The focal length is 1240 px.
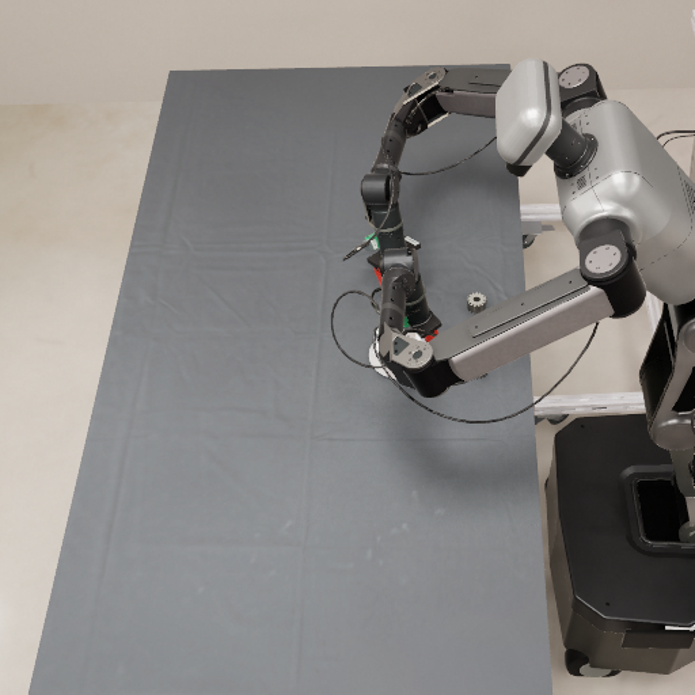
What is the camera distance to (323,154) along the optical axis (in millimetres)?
3030

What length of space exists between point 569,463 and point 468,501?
85.4 centimetres

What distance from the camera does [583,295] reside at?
202.9 centimetres

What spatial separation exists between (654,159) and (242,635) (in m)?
1.112

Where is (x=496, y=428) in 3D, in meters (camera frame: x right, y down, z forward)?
(0.293, 0.159, 2.443)

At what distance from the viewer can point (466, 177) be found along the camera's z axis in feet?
9.659

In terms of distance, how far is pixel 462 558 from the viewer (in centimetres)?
225.1

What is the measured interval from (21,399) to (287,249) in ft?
4.394

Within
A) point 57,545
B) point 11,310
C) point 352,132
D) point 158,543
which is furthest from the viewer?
point 11,310

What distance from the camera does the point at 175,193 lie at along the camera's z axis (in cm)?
296.3

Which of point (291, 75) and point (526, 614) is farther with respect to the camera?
point (291, 75)

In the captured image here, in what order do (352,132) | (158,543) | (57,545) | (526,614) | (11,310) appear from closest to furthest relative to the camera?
1. (526,614)
2. (158,543)
3. (352,132)
4. (57,545)
5. (11,310)

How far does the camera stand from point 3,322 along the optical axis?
3.993 m

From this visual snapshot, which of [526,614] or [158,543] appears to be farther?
[158,543]

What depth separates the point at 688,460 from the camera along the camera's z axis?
8.996ft

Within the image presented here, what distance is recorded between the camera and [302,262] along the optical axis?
2782mm

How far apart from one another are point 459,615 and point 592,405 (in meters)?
1.428

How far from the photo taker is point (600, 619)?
2831 mm

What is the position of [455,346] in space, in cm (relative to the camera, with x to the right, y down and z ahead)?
(18.1, -0.1, 208.2)

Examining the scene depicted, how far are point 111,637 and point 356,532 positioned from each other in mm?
476

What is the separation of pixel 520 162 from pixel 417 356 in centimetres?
36.9

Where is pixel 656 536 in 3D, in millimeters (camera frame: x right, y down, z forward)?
(744, 456, 2990)
